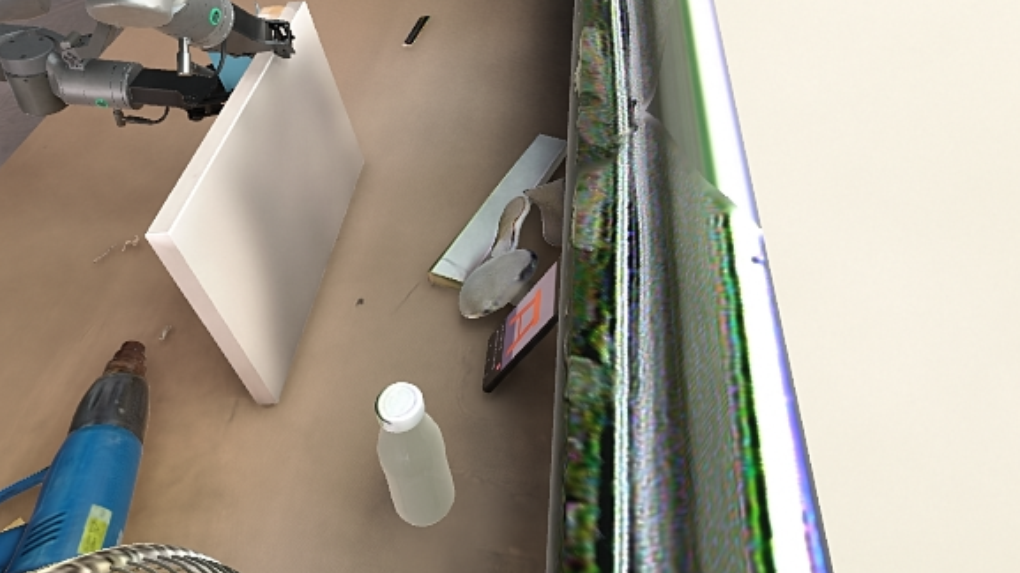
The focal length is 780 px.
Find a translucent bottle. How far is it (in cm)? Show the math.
Pixel: (421, 473)
Edge pixels: (387, 482), (446, 462)
Size in pixels = √((446 − 387)² + (482 − 462)²) = 62 px
Actual size ≈ 5.0 cm
Depth = focal length × actual size / size in pixels = 780 × 5.0 / 62 = 62.9 cm
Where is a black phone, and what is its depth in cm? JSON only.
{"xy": [508, 345], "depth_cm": 77.8}
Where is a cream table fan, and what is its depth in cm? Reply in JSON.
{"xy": [99, 563], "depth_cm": 38.8}
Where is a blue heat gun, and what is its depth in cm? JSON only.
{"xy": [112, 448], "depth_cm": 69.5}
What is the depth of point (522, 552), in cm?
67.6
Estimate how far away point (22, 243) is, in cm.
98.1
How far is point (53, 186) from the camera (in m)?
1.063
